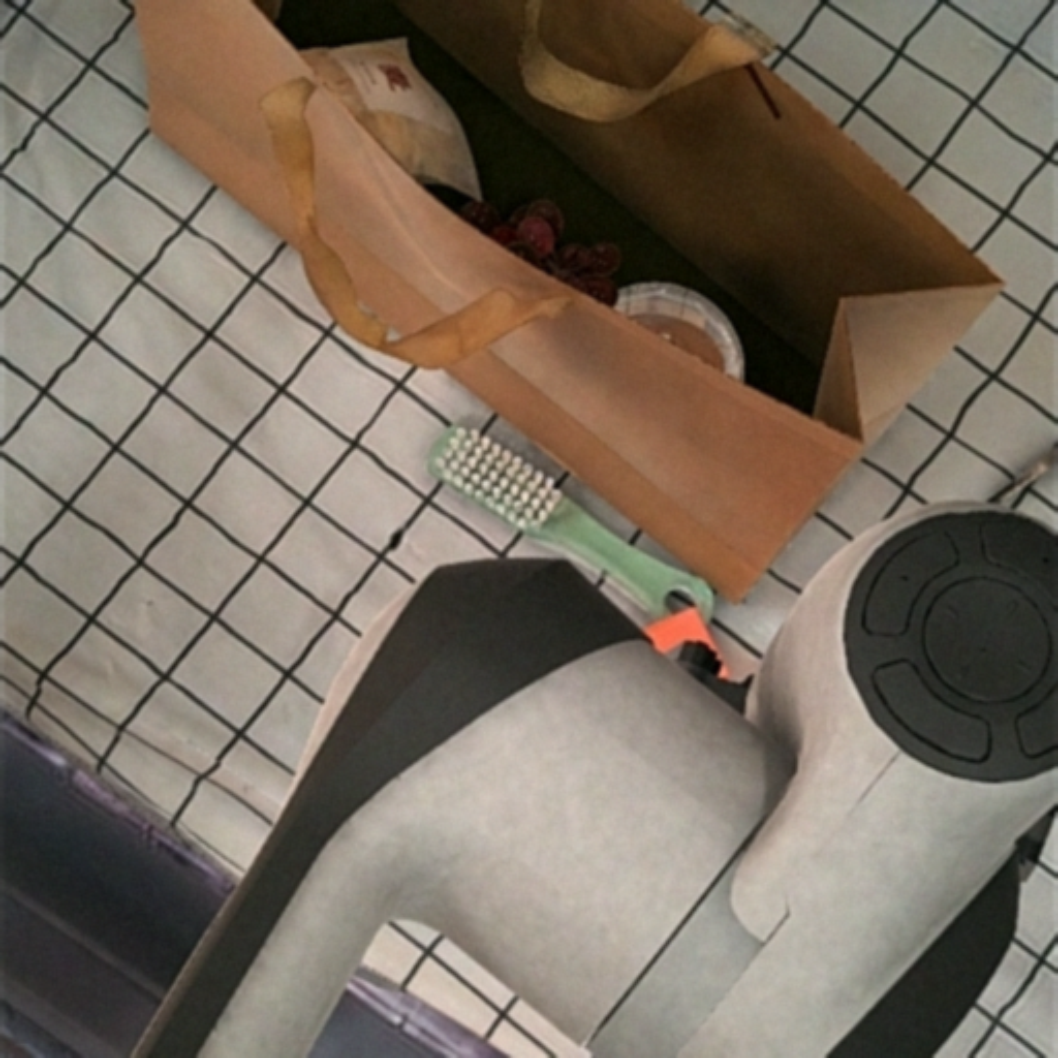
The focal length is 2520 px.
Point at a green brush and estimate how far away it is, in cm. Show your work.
Location: (550, 513)
Opposite edges: (434, 440), (710, 618)
Size in pixels = sqrt((710 - 434)^2 + (618 - 440)^2) = 328 px
Physical size: about 16.8 cm
Depth = focal length * physical size / size in pixels = 2520 * 16.8 / 328 = 129.1 cm
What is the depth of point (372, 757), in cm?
63.3
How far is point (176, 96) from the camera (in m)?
1.27
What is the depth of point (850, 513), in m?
1.29
